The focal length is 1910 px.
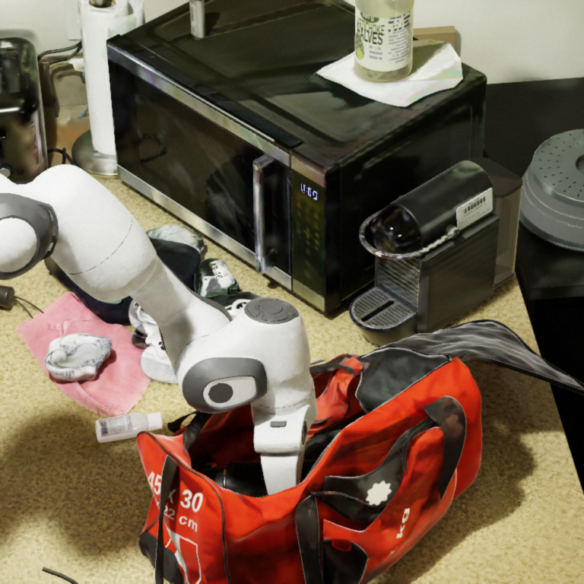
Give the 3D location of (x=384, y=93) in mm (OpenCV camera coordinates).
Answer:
(142, -306, 2945)

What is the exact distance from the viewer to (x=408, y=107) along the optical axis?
292.3 centimetres

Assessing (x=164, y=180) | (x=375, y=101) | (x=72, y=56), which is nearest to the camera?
(x=375, y=101)

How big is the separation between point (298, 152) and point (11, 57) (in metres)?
0.72

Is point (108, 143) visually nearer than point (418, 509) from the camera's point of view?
No

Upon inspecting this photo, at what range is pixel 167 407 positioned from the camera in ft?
9.37

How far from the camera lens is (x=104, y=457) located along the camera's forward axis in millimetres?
2779

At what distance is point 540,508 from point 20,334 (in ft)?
2.82

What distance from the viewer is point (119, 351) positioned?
9.645 ft

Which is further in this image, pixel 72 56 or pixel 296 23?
pixel 72 56

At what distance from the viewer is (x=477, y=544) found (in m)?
2.64

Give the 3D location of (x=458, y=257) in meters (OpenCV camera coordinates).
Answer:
(0.253, -0.053, 2.906)

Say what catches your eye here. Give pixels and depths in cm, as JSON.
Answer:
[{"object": "black coffee machine", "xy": [468, 218], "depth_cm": 289.6}, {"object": "white paper towel sheet", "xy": [427, 69], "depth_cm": 299.4}]

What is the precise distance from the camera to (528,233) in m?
3.19

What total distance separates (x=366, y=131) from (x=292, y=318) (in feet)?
1.63

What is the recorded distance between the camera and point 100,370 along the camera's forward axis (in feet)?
9.49

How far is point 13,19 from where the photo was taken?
11.024ft

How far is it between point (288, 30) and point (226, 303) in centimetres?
45.9
